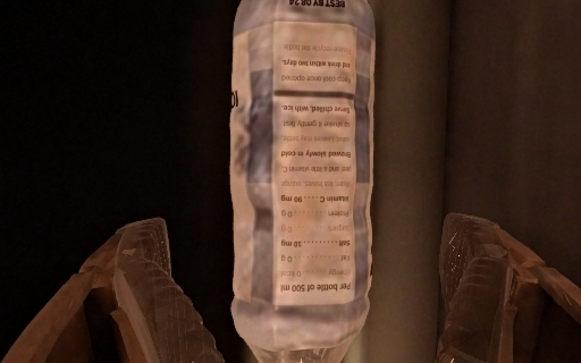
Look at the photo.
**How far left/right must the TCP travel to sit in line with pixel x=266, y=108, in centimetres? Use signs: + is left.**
1.5

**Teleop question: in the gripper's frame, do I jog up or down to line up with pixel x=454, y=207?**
down

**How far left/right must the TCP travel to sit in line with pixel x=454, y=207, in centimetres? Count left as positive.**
-8.1

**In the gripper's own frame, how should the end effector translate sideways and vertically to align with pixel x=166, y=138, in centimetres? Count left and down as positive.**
(7.5, -2.0)

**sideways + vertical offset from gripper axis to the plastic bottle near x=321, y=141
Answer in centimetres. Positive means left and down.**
(-0.7, -3.4)

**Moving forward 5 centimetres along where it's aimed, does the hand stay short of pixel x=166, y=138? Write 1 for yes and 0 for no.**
1

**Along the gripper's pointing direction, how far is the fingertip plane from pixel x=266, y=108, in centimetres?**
1.4

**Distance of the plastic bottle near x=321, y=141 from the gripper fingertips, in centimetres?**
3.6

